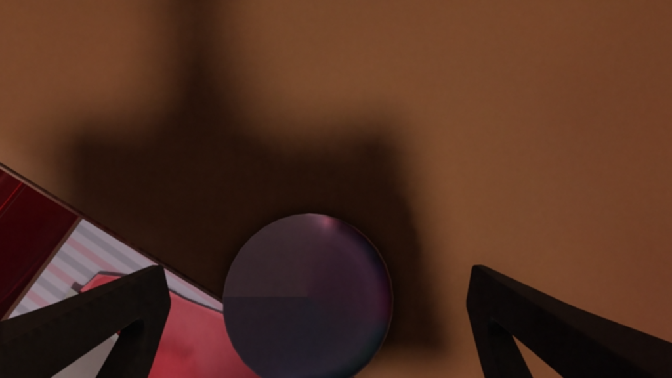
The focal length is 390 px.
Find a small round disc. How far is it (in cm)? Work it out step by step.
Pixel: (294, 286)
Edges: (223, 295), (393, 295)
Apparent size = 393 - 223 = 170 px
True size ≈ 5.4 cm
Depth = focal length · true size / apparent size = 390 · 5.4 / 170 = 12.4 cm
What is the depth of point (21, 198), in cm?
53.1
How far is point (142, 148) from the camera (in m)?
0.152
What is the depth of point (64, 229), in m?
0.631
